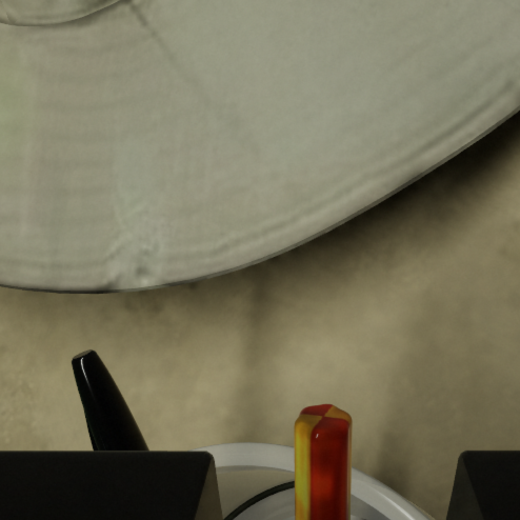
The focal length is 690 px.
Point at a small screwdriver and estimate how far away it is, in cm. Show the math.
Location: (322, 487)
Endpoints: (294, 465), (351, 465)
Size in pixels = 351 - 294 = 57 px
Actual size ≈ 1.1 cm
Depth = focal length × actual size / size in pixels = 690 × 1.1 / 57 = 13.3 cm
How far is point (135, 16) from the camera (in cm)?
21.1
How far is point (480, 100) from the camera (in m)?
0.18
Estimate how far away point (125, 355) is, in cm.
23.8
